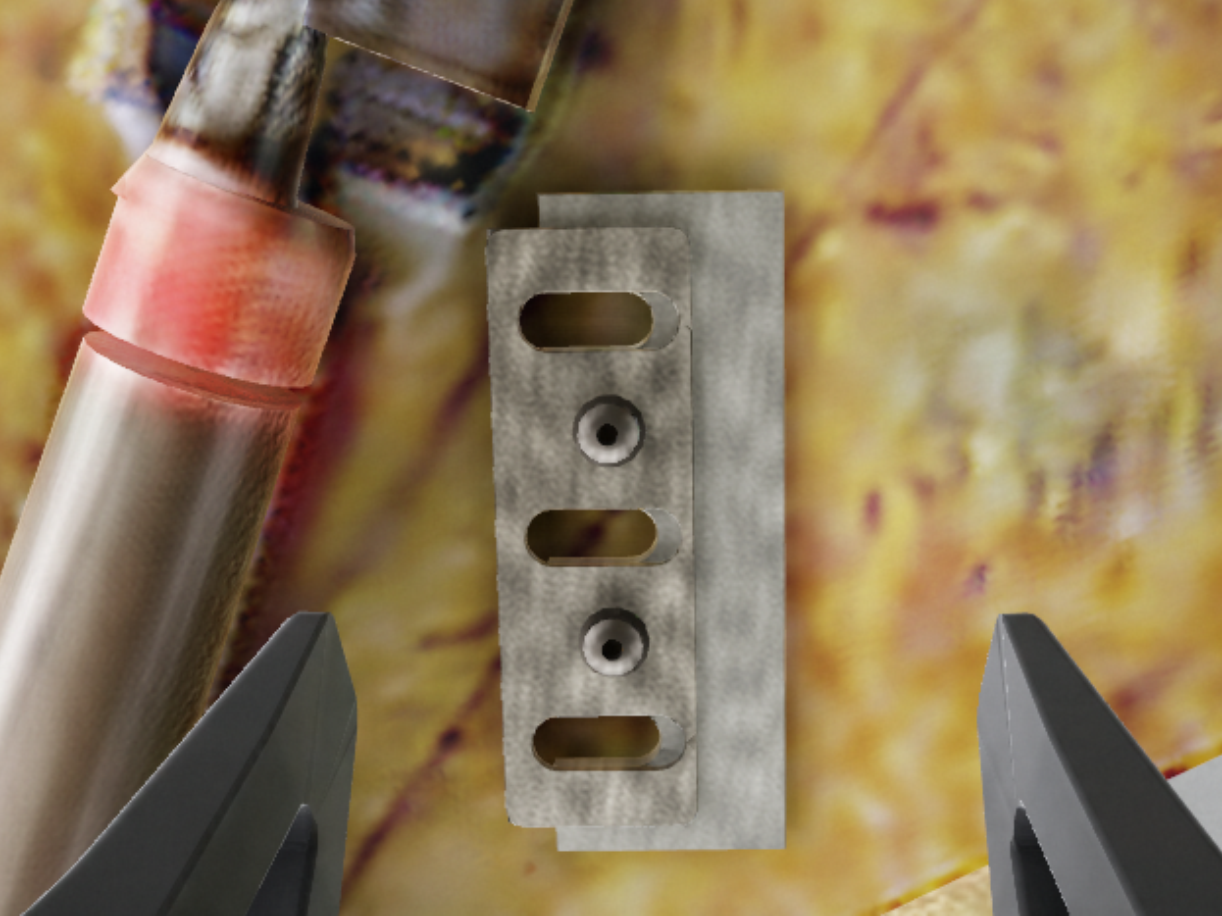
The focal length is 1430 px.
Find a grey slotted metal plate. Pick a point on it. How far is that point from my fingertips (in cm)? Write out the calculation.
Where the fingertips would meet: pixel (666, 656), depth ≈ 12.0 cm
Grey slotted metal plate: pixel (650, 638), depth ≈ 17.4 cm
Forward = object depth − fingertip depth = 17.4 − 12.0 = 5.4 cm
Right of the fingertips ≈ -0.3 cm
Down from the fingertips ≈ 0.6 cm
Total distance = √(forward² + right² + down²) = √(5.4² + (-0.3)² + 0.6²) = 5.4 cm
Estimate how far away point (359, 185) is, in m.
0.170
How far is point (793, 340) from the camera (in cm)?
17.2
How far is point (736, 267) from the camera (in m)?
0.168
